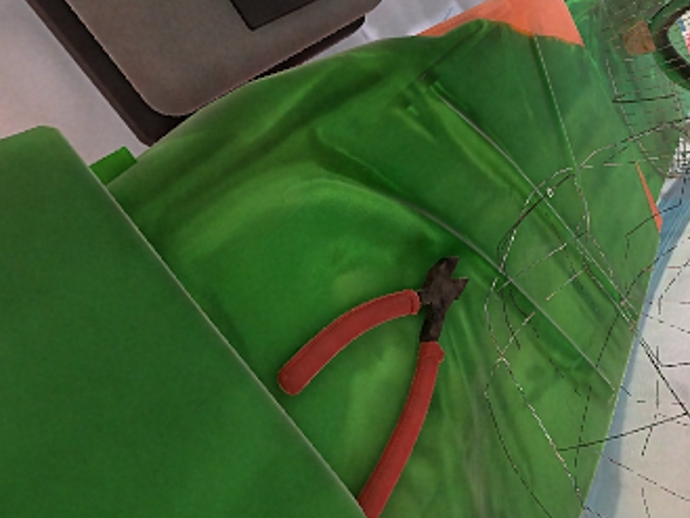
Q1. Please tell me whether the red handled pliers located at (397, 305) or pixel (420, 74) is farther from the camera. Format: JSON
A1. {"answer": "pixel (420, 74)"}

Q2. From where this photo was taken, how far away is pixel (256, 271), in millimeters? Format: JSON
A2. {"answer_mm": 223}

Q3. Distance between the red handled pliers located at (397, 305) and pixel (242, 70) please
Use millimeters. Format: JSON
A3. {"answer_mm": 357}

